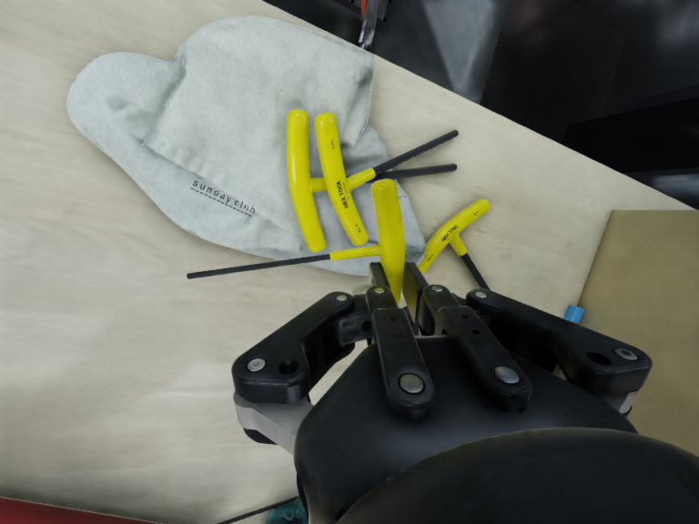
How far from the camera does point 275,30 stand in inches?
8.44

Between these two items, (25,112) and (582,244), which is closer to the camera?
(25,112)

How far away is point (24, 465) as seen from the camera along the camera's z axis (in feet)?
0.862

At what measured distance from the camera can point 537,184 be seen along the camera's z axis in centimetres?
38.7

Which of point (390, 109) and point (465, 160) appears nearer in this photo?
point (390, 109)

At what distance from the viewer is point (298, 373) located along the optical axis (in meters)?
0.077

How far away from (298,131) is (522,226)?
33.9 centimetres

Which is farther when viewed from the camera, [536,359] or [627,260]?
[627,260]

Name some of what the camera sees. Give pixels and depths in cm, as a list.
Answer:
- large yellow-handled wrench (471, 213): 34.4 cm
- yellow handled wrench (300, 196): 25.6 cm
- small yellow wrench (382, 204): 14.5 cm

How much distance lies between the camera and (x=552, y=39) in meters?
1.344

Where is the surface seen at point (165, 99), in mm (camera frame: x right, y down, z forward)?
(-148, -130, 218)

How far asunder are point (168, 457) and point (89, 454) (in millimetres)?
72

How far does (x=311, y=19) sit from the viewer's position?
375mm

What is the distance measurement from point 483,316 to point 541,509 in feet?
0.317

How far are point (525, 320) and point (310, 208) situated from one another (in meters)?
0.204

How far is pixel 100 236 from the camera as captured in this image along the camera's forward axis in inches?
9.75

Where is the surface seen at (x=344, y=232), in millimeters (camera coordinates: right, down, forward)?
(-5, -32, 292)

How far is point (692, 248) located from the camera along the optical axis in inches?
13.81
